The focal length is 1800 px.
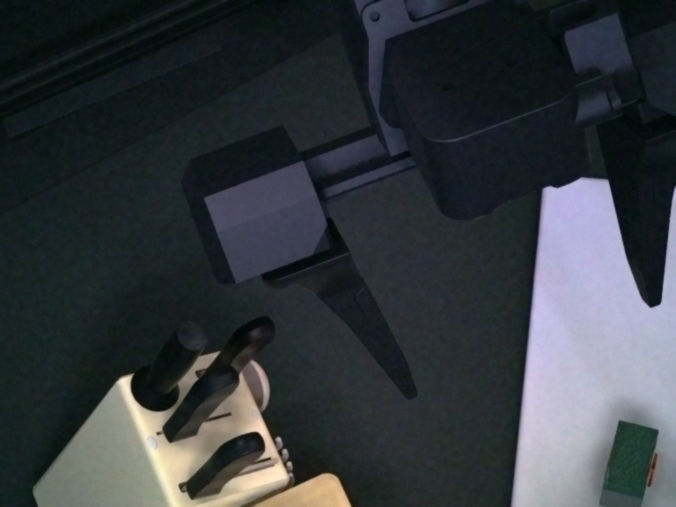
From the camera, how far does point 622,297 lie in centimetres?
96.3

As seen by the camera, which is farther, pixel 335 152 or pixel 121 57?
pixel 121 57

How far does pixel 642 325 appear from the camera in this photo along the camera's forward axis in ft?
3.139

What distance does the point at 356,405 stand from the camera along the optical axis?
964 millimetres

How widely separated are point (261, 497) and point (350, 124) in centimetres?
25.6

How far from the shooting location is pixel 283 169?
22.22 inches

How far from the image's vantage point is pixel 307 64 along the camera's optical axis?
3.391 feet

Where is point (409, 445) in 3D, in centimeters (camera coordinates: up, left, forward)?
(-10.2, -3.8, 95.4)

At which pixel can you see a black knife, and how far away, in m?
(238, 458), 0.787 m

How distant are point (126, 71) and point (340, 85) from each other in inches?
4.93

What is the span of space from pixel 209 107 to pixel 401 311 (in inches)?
6.55

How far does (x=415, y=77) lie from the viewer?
529 millimetres

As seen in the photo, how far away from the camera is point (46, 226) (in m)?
1.015

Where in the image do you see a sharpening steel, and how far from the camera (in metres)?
(157,397), 0.837 metres

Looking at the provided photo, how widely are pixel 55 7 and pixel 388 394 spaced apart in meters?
0.311

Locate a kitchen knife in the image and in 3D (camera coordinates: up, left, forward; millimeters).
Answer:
(206, 394), at (-63, 59, 800)

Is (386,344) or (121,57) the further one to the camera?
(121,57)

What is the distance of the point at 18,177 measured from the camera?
1028 mm

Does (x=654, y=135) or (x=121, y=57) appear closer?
(x=654, y=135)

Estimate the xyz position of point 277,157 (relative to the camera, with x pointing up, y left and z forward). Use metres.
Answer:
(0.031, 0.019, 0.576)
